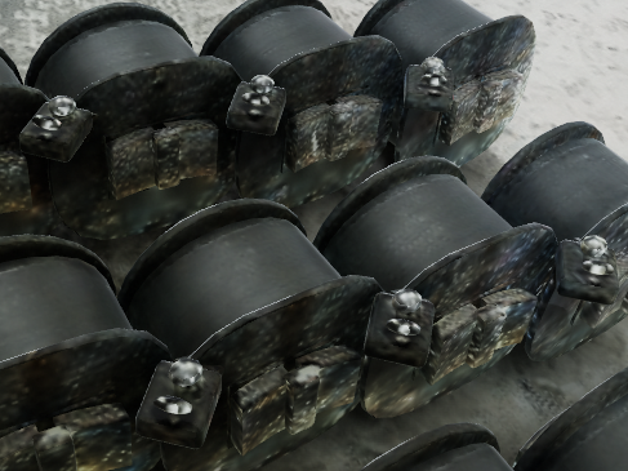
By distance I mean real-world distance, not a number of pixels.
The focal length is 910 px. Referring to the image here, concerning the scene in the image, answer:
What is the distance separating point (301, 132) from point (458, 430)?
2.47 inches

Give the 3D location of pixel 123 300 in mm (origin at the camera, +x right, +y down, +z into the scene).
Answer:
(-25, 9, 120)

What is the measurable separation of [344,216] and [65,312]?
43 millimetres

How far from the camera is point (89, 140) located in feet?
0.453

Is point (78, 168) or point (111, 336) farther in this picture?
point (78, 168)

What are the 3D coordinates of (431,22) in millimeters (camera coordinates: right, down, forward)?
(22, -39, 167)

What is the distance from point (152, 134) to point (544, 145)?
0.062 meters

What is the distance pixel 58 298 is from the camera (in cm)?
10.9

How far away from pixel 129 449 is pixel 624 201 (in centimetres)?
8.2

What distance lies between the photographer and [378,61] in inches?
6.16

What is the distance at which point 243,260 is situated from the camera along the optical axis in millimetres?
118

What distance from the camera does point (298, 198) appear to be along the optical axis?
0.549 ft

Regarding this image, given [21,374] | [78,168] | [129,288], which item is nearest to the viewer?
[21,374]

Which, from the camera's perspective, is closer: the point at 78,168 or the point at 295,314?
the point at 295,314

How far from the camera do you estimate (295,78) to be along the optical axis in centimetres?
14.7

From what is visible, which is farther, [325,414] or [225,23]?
[225,23]

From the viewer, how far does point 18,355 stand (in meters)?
0.101

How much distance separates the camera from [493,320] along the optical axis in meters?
0.126

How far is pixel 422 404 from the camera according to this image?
143mm

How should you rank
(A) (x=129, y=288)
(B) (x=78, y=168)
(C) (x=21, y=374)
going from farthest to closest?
1. (B) (x=78, y=168)
2. (A) (x=129, y=288)
3. (C) (x=21, y=374)

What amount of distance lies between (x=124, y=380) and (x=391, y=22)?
0.090 metres

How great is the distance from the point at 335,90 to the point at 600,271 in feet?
0.180

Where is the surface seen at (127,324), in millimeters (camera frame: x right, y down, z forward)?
(-23, 11, 114)
